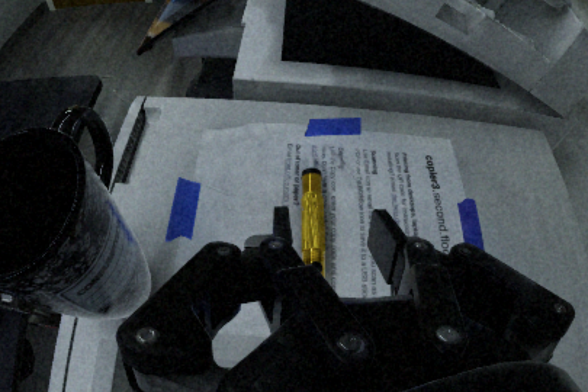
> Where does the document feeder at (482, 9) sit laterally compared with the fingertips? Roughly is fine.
Right by 21 cm.
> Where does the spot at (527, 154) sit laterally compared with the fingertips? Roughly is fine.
Right by 30 cm.
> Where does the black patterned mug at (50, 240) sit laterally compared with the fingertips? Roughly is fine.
Left by 19 cm.
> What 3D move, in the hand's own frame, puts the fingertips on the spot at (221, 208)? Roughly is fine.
Left by 7 cm, down by 5 cm, forward by 13 cm.
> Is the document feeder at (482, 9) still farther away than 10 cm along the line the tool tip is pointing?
Yes.
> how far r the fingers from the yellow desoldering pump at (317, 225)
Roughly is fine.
About 11 cm.
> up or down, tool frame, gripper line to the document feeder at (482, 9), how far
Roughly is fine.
Up by 16 cm.
